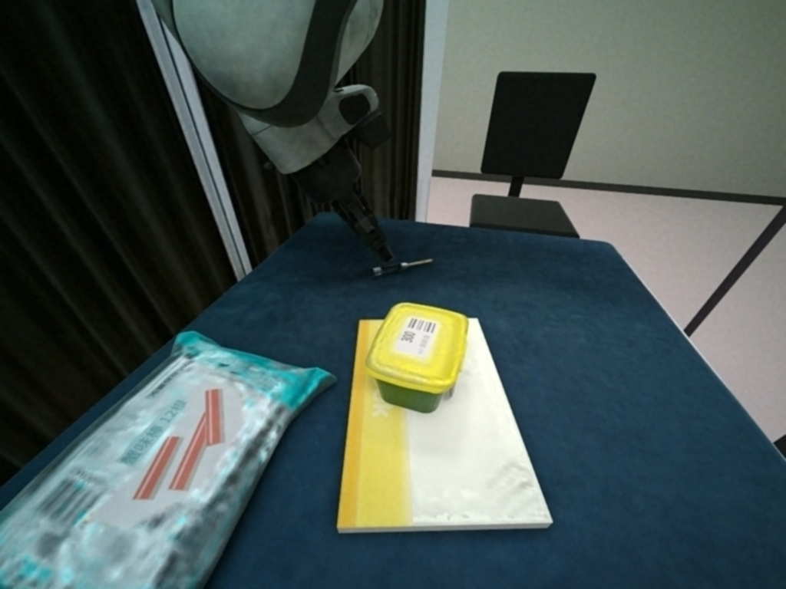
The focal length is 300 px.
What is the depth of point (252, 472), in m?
0.21
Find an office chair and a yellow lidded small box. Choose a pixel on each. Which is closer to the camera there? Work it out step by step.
Office chair: at (536, 120), depth ≈ 137.1 cm
Yellow lidded small box: at (414, 346), depth ≈ 25.7 cm
Compare the depths: 25.7 < 137.1
Closer to the camera: yellow lidded small box
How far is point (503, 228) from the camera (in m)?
1.25
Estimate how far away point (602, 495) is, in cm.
22.8
